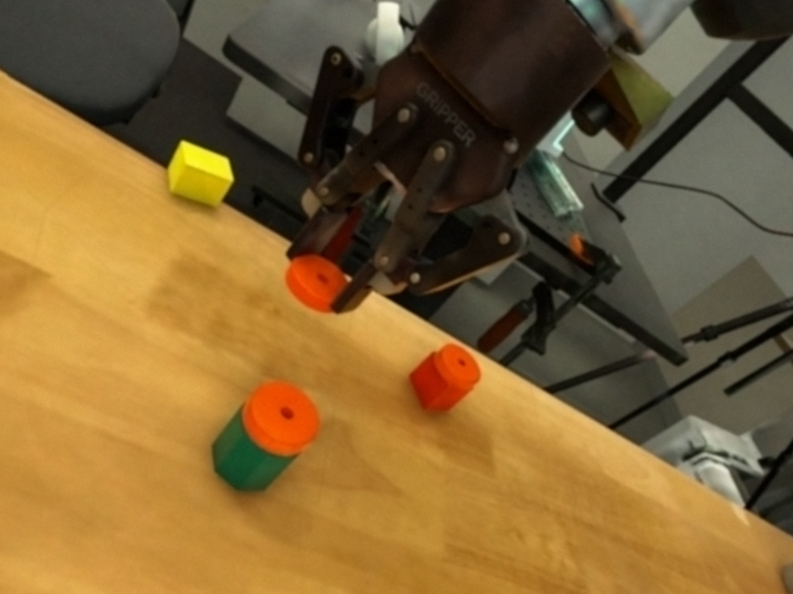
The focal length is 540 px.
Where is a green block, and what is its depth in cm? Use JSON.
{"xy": [259, 468], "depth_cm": 26.5}
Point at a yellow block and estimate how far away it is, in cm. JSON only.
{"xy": [210, 184], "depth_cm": 39.2}
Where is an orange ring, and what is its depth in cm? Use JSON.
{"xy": [309, 280], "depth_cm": 29.3}
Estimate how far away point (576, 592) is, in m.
0.387
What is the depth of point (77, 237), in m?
0.317
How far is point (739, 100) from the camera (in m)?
0.815
